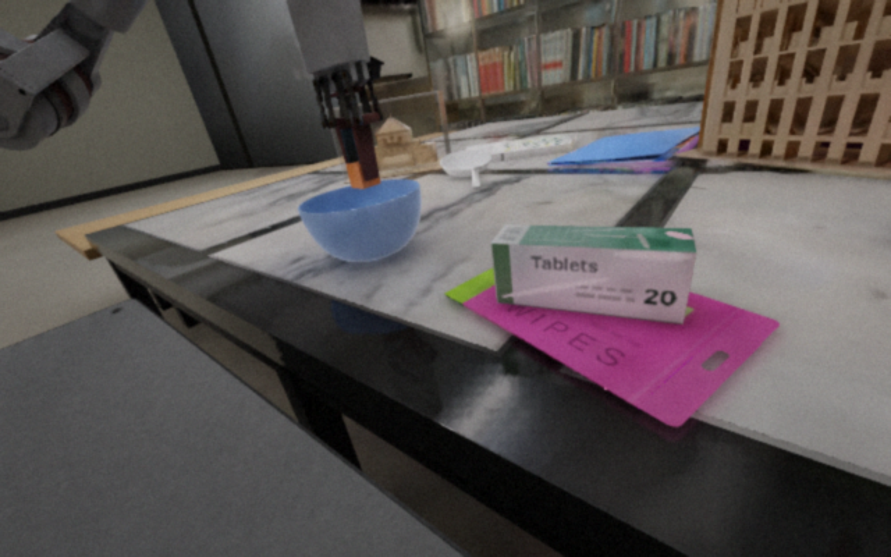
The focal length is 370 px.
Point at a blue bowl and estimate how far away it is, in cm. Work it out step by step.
Pixel: (371, 220)
Edge pixels: (307, 232), (420, 213)
Size in the image = √((420 - 307)² + (232 - 213)²) = 115 px
Actual size ≈ 13.0 cm
Depth = focal length × actual size / size in the image = 370 × 13.0 / 115 = 41.8 cm
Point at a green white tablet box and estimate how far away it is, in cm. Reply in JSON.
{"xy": [655, 283], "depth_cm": 24.3}
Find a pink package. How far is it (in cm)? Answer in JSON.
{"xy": [664, 351], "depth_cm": 23.0}
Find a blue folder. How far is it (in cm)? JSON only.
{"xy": [600, 149], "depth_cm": 82.4}
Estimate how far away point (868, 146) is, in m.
0.461
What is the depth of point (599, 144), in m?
0.899
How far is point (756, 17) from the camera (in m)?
0.523
